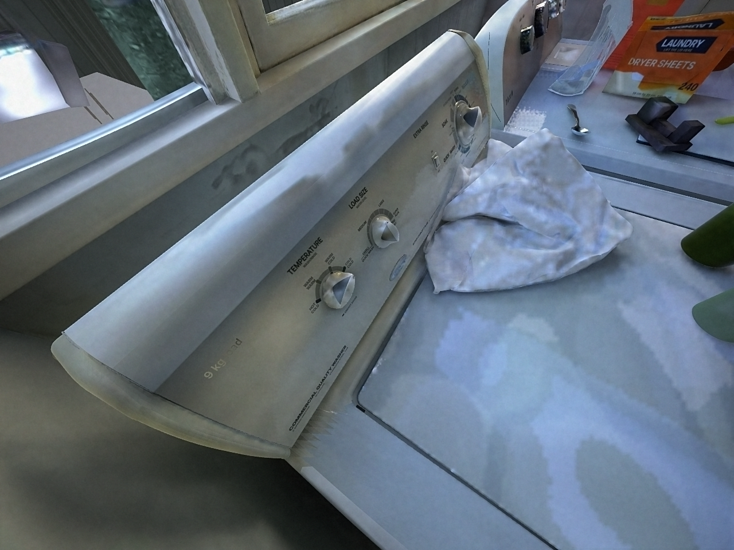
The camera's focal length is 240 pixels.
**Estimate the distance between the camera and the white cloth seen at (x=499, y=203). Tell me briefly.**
0.359 m from the camera.

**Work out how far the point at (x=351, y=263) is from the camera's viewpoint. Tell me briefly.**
0.272 m, roughly.

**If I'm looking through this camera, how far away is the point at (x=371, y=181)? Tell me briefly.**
Somewhere near 0.288 m.

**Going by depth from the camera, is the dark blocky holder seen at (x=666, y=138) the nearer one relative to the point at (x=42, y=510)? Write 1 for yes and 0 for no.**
0

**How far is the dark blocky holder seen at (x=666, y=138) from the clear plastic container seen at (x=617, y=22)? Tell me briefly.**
Straight line: 0.317 m.

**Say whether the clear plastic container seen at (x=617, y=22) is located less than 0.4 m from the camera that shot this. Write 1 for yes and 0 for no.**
0

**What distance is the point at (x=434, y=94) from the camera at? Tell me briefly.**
I'd say 0.366 m.

